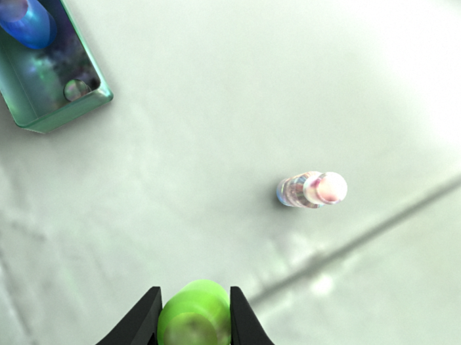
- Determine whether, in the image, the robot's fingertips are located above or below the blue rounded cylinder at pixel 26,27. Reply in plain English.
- The robot's fingertips appear below the blue rounded cylinder at pixel 26,27 in the image.
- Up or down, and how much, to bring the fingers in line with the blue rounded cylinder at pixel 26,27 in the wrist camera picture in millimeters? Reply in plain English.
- 86 mm up relative to the gripper axis.
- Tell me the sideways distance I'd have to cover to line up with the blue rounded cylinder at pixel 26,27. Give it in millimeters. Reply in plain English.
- Best guess: 134 mm to the left.
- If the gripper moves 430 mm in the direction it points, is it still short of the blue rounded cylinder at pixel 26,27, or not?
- No
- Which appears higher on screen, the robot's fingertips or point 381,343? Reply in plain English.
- In the photo, the robot's fingertips appear higher than point 381,343.
